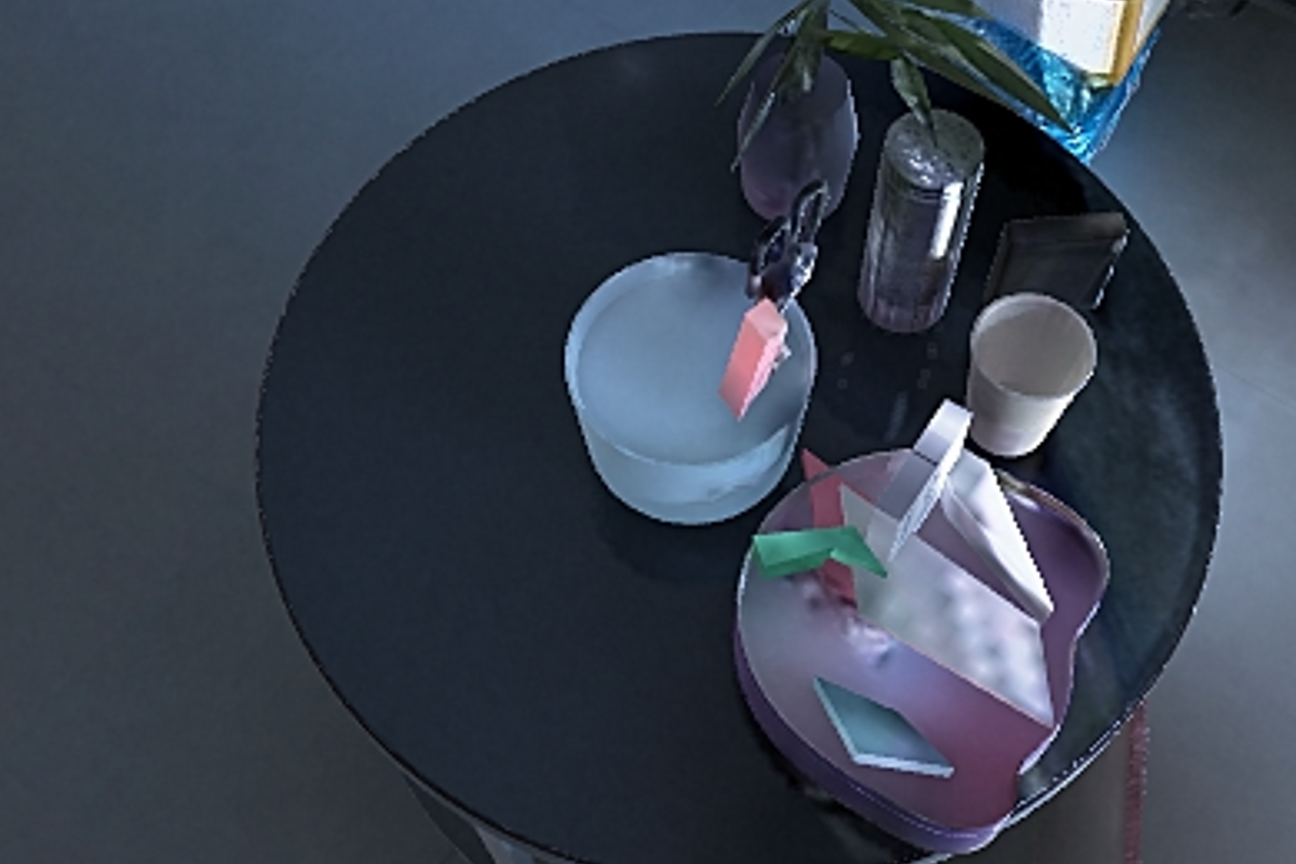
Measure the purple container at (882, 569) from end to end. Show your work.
Real span ~ 24.4 cm
Opposite edges: (817, 787), (1000, 471)
Apparent span = sqrt((1000 - 817)**2 + (787 - 471)**2) = 365 px
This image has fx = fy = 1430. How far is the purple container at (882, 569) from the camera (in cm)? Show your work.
Depth = focal length * real span / apparent span = 1430 * 24.4 / 365 = 95.6 cm
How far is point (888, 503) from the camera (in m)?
0.902
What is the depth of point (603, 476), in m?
1.040
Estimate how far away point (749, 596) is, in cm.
97.5
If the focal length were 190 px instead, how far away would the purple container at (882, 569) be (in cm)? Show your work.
Depth = focal length * real span / apparent span = 190 * 24.4 / 365 = 12.7 cm
